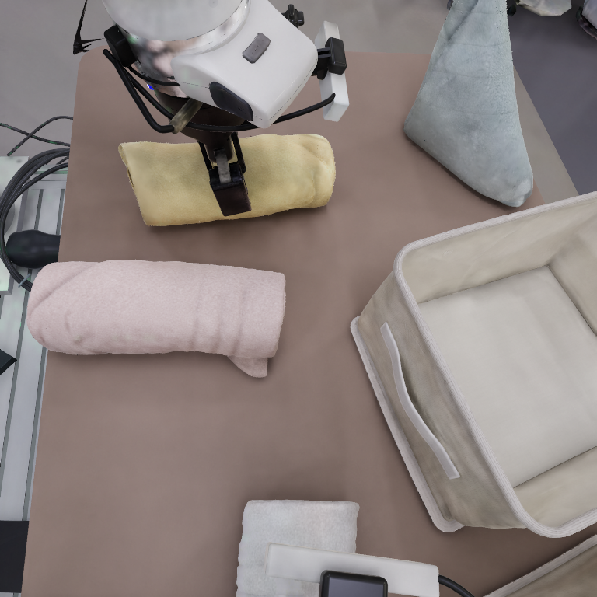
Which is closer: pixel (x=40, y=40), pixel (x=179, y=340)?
pixel (x=179, y=340)
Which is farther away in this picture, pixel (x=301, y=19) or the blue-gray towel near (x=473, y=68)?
the blue-gray towel near (x=473, y=68)
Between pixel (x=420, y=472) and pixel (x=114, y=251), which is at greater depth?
pixel (x=114, y=251)
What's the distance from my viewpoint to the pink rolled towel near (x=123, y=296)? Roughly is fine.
37 centimetres
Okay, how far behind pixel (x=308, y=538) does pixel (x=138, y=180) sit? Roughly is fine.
11 centimetres
